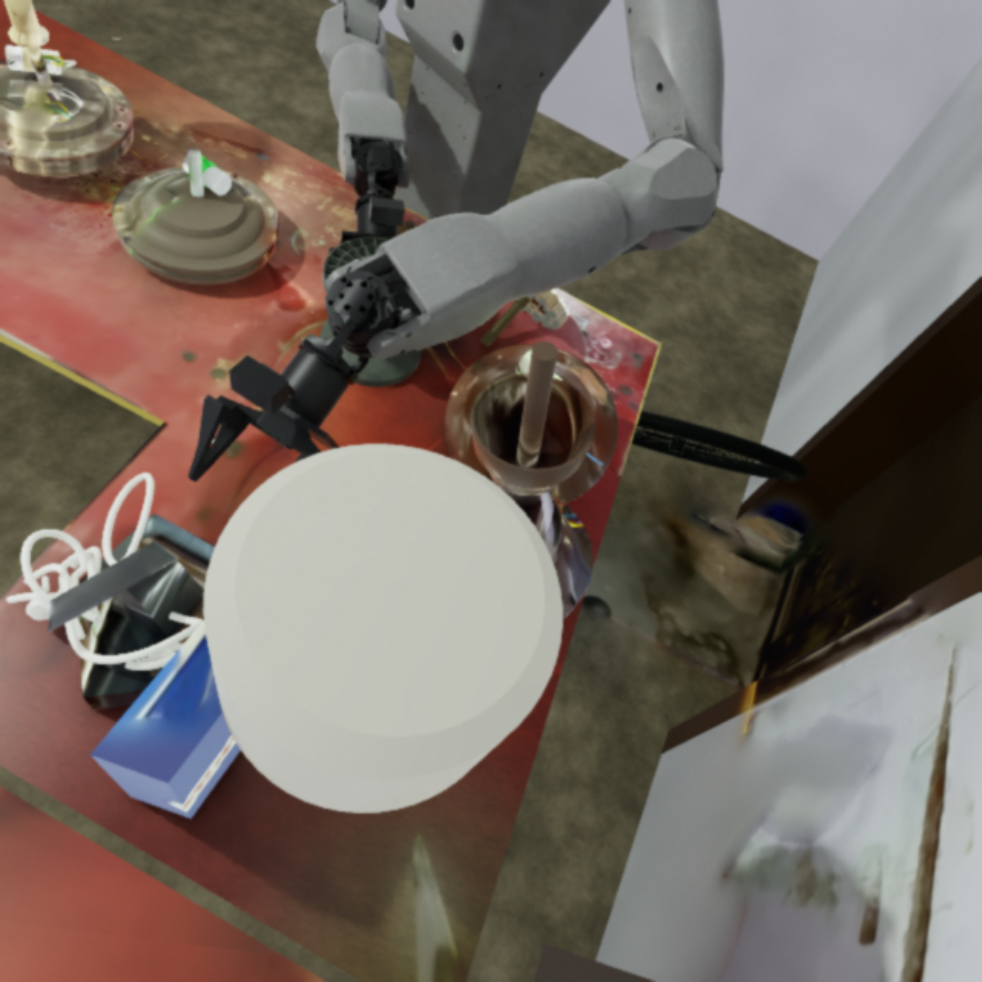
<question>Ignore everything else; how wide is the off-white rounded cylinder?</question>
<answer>Measured across, the off-white rounded cylinder comes to 25.3 cm.</answer>
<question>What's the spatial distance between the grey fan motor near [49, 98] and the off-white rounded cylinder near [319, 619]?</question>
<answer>The segment joining the grey fan motor near [49, 98] and the off-white rounded cylinder near [319, 619] has a length of 97.0 cm.</answer>
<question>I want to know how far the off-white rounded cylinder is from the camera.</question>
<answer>The image puts the off-white rounded cylinder at a depth of 46.1 cm.</answer>
